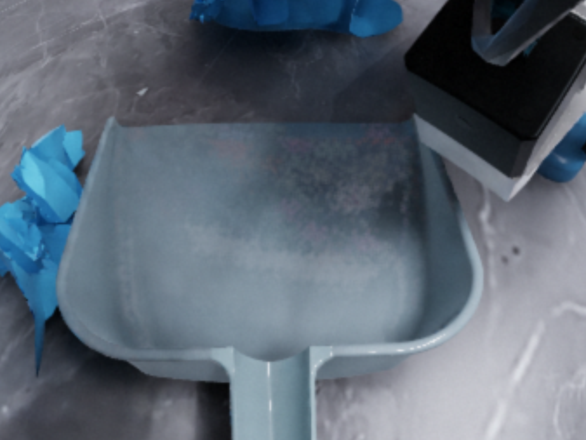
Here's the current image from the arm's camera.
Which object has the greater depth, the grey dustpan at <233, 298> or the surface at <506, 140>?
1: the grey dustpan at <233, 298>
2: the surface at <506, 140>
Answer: 1: the grey dustpan at <233, 298>
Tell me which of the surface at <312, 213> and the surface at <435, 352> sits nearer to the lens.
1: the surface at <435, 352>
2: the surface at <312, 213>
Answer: 1: the surface at <435, 352>
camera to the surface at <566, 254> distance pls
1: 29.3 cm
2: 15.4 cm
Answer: 2: 15.4 cm
